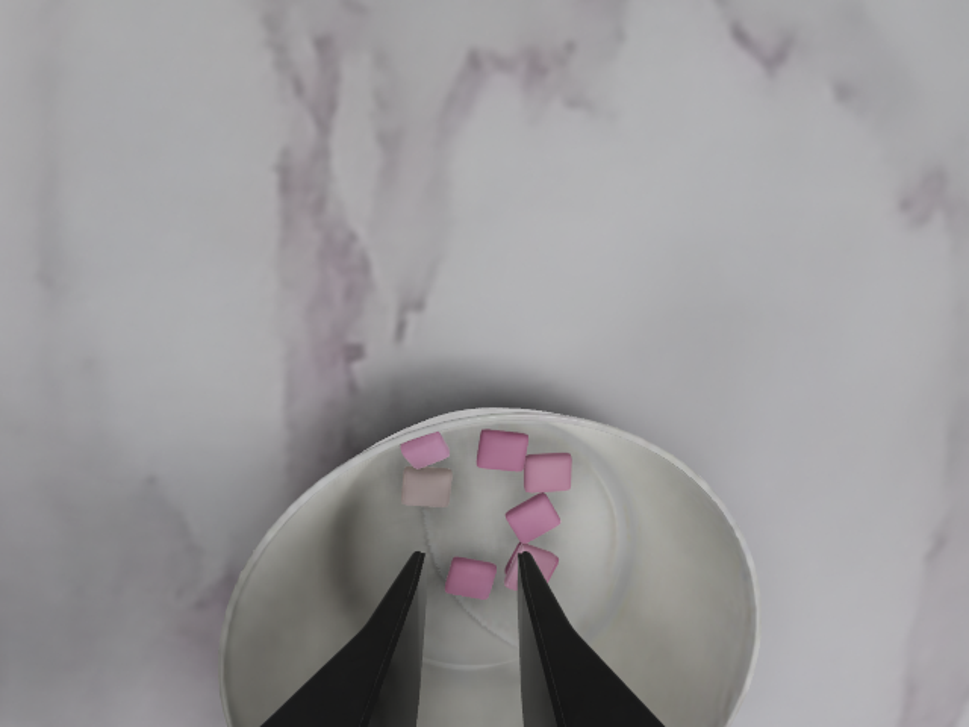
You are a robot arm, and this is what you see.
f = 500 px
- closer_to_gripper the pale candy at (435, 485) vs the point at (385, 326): pale candy at (435, 485)
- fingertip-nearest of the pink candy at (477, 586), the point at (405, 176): pink candy at (477, 586)
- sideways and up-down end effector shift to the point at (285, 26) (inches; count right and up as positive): [-2, +5]
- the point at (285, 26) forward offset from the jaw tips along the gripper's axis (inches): 1
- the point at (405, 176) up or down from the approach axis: up
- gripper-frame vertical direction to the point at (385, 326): up
